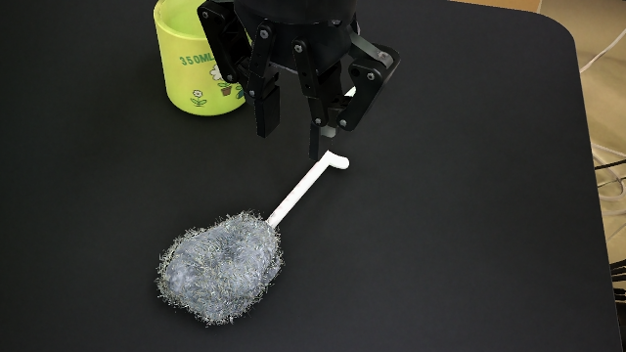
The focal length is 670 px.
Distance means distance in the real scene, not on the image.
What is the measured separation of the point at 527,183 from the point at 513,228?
0.190 feet

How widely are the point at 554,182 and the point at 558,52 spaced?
0.669 feet

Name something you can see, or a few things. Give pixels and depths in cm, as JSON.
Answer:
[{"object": "scrubber brush", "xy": [242, 267], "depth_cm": 47.3}]

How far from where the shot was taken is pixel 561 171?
62.1cm

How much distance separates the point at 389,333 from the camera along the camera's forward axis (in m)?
0.499

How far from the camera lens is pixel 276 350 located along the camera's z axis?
48.5 cm

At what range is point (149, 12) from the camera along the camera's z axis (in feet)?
2.496

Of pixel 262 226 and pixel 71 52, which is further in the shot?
pixel 71 52

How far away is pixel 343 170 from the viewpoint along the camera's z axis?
0.609 metres

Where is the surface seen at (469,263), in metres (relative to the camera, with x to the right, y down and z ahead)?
(0.127, 0.071, 0.546)

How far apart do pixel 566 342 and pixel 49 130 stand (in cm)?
48.3

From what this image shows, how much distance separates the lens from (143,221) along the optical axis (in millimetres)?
559

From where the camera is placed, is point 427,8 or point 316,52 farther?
point 427,8

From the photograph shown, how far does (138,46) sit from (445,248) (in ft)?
1.288

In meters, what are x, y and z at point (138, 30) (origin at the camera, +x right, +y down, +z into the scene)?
(-0.192, -0.160, 0.736)

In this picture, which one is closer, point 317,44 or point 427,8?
point 317,44

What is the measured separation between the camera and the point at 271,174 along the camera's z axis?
601mm

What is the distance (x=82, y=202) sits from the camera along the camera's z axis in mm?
569
